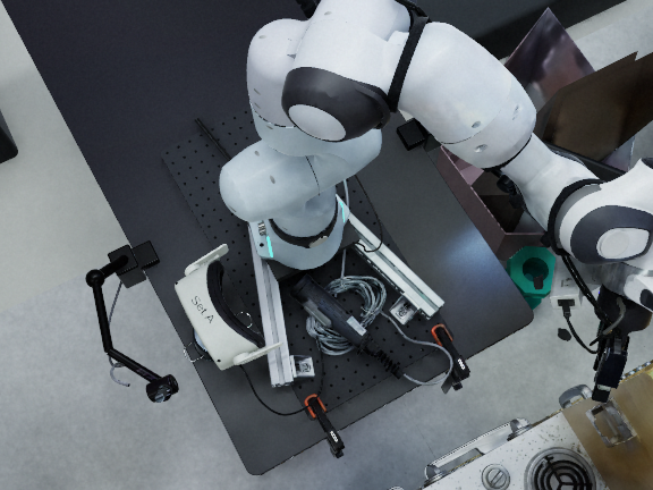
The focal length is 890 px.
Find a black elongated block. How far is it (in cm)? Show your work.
Location: (331, 306)
Opposite edges: (297, 283), (400, 377)
Span in the image = sqrt((400 - 297)^2 + (377 - 283)^2) = 139 px
Physical span ≈ 24.8 cm
Distance = focal length * physical span / span in the image = 890 * 24.8 / 139 = 158.8 cm
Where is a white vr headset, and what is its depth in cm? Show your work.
Location: (210, 305)
Opposite edges: (196, 262), (252, 360)
Span in the image = sqrt((252 - 196)^2 + (360 - 262)^2) = 113 px
Physical span ≈ 20.3 cm
Distance = focal length * physical span / span in the image = 890 * 20.3 / 113 = 159.9 cm
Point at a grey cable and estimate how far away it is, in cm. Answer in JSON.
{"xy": [367, 320], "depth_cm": 162.5}
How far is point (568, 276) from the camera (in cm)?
121.4
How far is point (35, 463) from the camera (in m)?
2.290
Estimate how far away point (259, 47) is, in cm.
105.8
